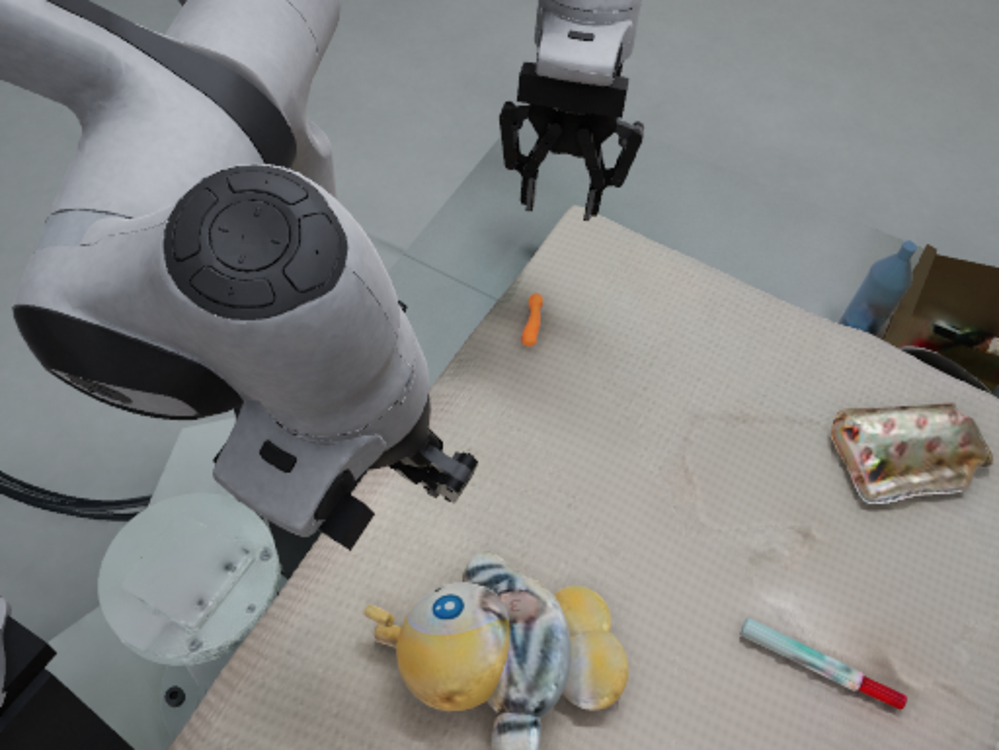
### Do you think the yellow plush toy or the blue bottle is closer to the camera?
yellow plush toy

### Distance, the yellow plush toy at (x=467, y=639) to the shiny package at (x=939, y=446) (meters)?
0.551

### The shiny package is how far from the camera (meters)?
0.964

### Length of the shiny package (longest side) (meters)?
0.158

